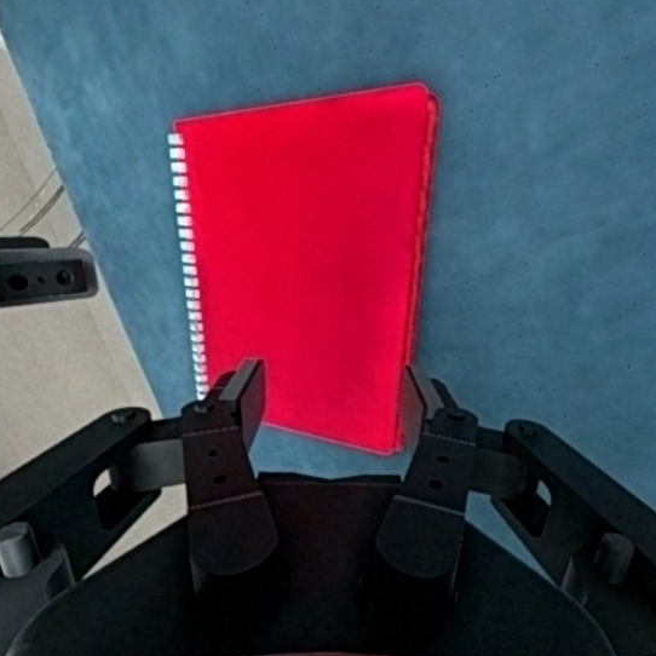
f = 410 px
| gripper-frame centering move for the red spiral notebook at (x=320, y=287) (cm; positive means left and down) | 1.0, -1.5 |
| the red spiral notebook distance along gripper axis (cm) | 12.2 |
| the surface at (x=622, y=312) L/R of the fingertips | right |
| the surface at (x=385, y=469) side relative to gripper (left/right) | right |
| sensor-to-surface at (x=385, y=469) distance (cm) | 30.1 |
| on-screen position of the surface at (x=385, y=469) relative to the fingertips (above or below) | below |
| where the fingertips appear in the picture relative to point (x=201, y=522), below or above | above |
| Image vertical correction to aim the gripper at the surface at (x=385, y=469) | down |
